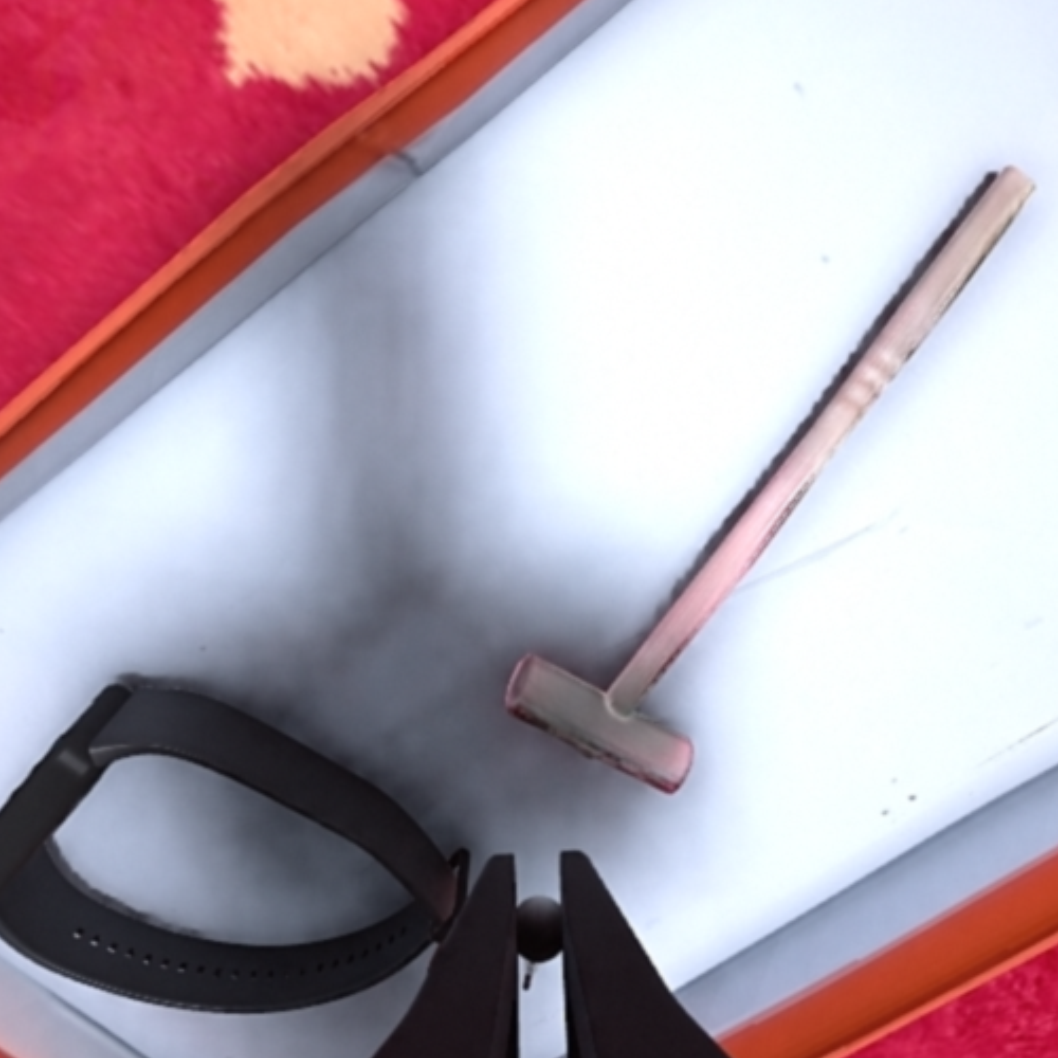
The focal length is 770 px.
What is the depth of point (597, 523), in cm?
15.3
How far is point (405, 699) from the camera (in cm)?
16.2
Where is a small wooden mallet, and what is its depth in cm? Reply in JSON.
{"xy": [544, 692], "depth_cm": 15.2}
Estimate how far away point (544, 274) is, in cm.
13.5
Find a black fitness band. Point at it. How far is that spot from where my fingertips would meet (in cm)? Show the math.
Where the fingertips would meet: at (538, 890), depth: about 10.1 cm
Black fitness band: at (252, 754), depth: about 14.8 cm
Ahead = object depth - fingertip depth = 14.8 - 10.1 = 4.7 cm
Right of the fingertips: about -5.6 cm
Down from the fingertips: about -0.4 cm
Total distance = sqrt(ahead^2 + right^2 + down^2) = sqrt(4.7^2 + (-5.6)^2 + (-0.4)^2) = 7.3 cm
